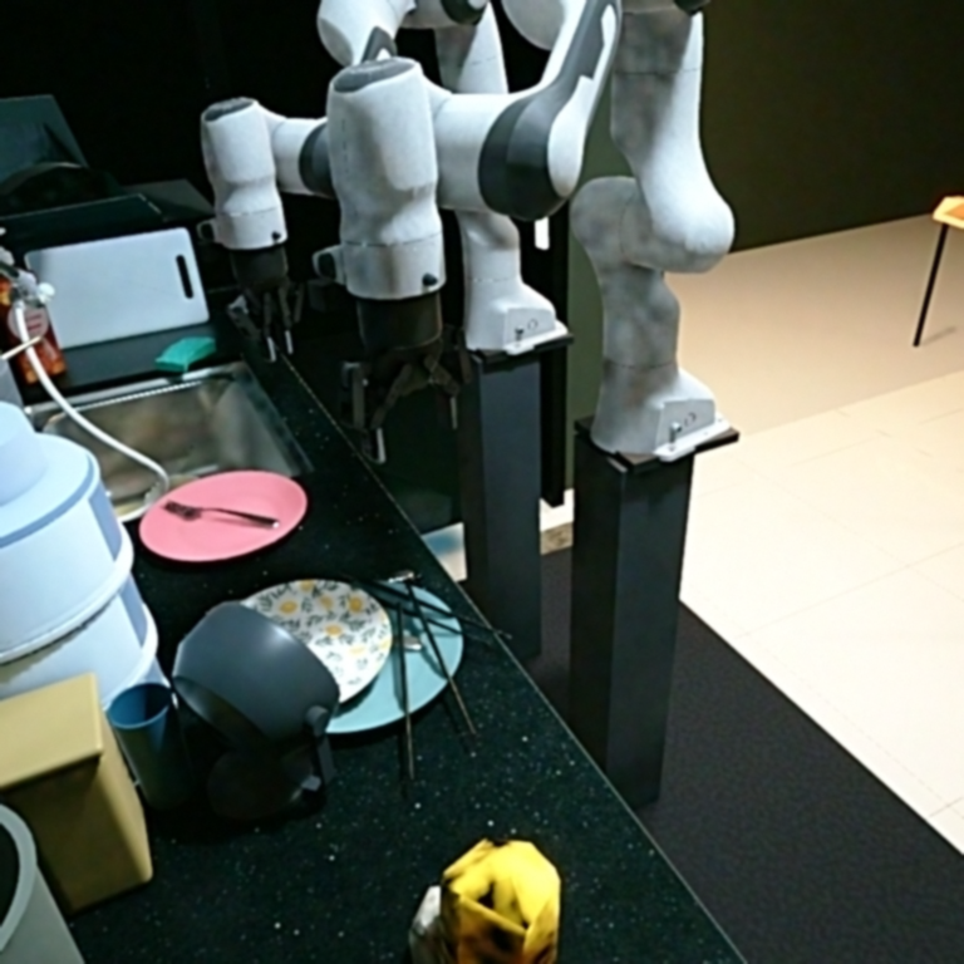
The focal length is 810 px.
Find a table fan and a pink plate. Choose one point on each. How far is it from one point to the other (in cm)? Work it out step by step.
Table fan: pixel (266, 668), depth ≈ 66.5 cm
Pink plate: pixel (197, 530), depth ≈ 113.0 cm
Gap in the image plane ≈ 23.5 cm
Depth gap = 113.0 - 66.5 = 46.5 cm
Distance = sqrt(gap in the image plane^2 + depth gap^2) = sqrt(23.5^2 + 46.5^2) = 52.1 cm
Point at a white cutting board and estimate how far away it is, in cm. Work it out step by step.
Location: (118, 301)
Edges: (107, 239), (125, 336)
Span in pixels = sqrt((125 - 107)^2 + (336 - 239)^2) = 99 px
Real span ≈ 20.9 cm
Distance = focal length * real span / span in pixels = 810 * 20.9 / 99 = 171.0 cm
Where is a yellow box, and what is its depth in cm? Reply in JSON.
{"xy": [68, 801], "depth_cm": 60.3}
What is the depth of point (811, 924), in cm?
147.7
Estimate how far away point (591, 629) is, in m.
1.472
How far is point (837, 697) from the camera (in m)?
1.947
